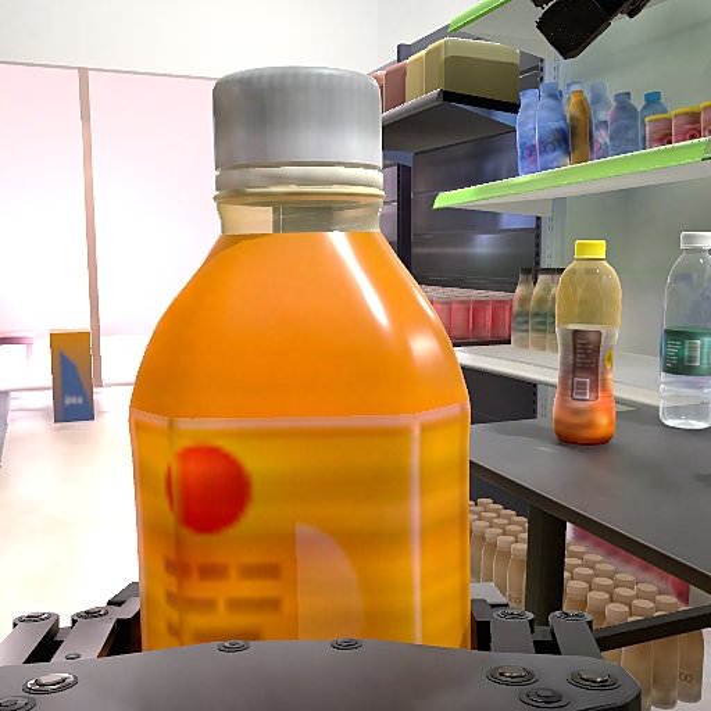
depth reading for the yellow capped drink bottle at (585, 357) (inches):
32.5
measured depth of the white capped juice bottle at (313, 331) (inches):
5.1
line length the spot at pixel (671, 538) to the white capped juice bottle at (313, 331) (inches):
20.4
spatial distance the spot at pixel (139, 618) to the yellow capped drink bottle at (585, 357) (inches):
29.0
